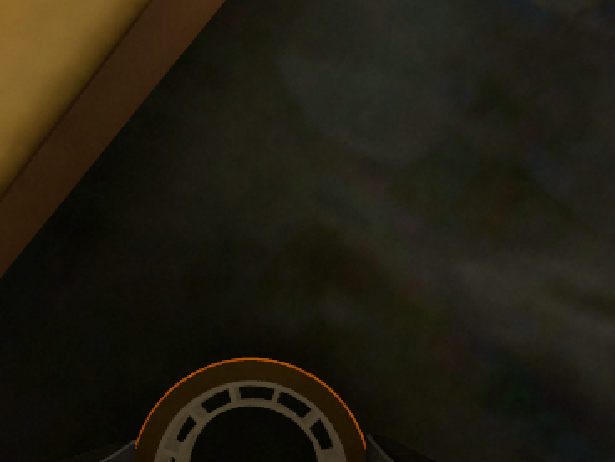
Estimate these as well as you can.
How far away from the viewer does pixel (74, 74) sit?
100 mm
I'd like to know the distance between pixel (144, 66) and pixel (137, 25).
12 mm
What's the as-the-crow-flies distance from pixel (321, 397) to pixel (177, 405)?
26 mm
How far does pixel (238, 365) lie from the point of view of this shot?
96 mm
Please tell me the depth of pixel (321, 397) as seen from the camera.
95 mm
